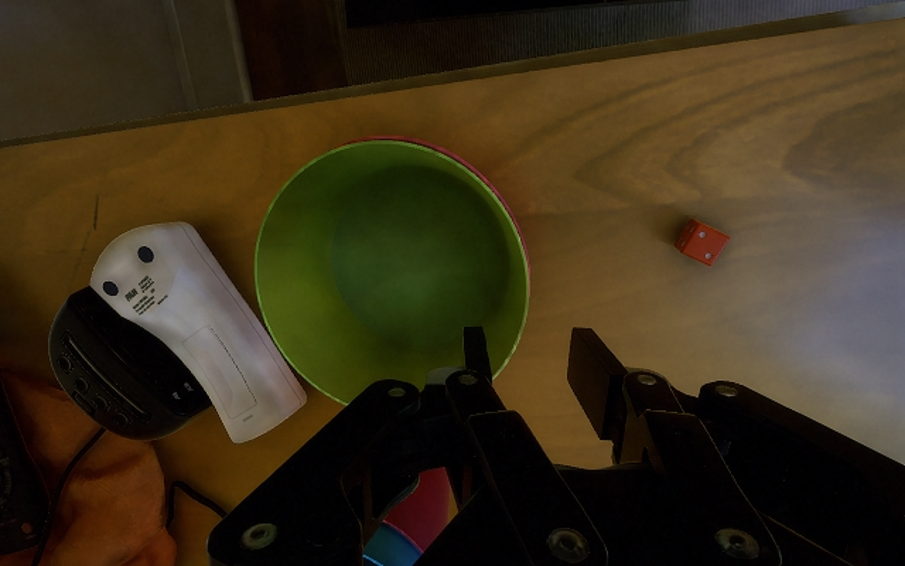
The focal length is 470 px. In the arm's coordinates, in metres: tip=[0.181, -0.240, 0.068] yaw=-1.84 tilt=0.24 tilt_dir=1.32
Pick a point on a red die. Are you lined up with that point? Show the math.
Red die: pixel (710, 244)
Going straight down, the gripper lands at: (533, 287)
Gap right in the picture: about 0.075 m
Gap up in the picture: about 0.032 m
Picture right, in the arm's axes = (cos(yaw), sin(yaw)) = (cos(-1.84), sin(-1.84)) = (-0.266, -0.964)
Picture up, in the arm's axes = (-sin(yaw), cos(yaw)) = (0.964, -0.266)
Move = gap right * picture right + gap up * picture up = 0.075 * (-0.266, -0.964) + 0.032 * (0.964, -0.266) = (0.011, -0.081) m
Target = tip + move = (0.181, -0.240) + (0.011, -0.081) = (0.192, -0.321) m
Length of the move = sqrt(0.011^2 + (-0.081)^2) = 0.082 m
Lined up (within 0.02 m)? 0.082 >= 0.02, so no
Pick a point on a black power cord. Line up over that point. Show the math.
Black power cord: pixel (40, 549)
Going straight down, the gripper lands at: (533, 287)
Gap right in the picture: about -0.290 m
Gap up in the picture: about -0.179 m
Picture right, in the arm's axes = (cos(yaw), sin(yaw)) = (cos(-1.84), sin(-1.84)) = (-0.266, -0.964)
Picture up, in the arm's axes = (-sin(yaw), cos(yaw)) = (0.964, -0.266)
Move = gap right * picture right + gap up * picture up = -0.290 * (-0.266, -0.964) + (-0.179) * (0.964, -0.266) = (-0.095, 0.327) m
Target = tip + move = (0.181, -0.240) + (-0.095, 0.327) = (0.086, 0.087) m
Length of the move = sqrt((-0.095)^2 + 0.327^2) = 0.341 m
Lined up before moving (within 0.02 m)? 0.341 >= 0.02, so no
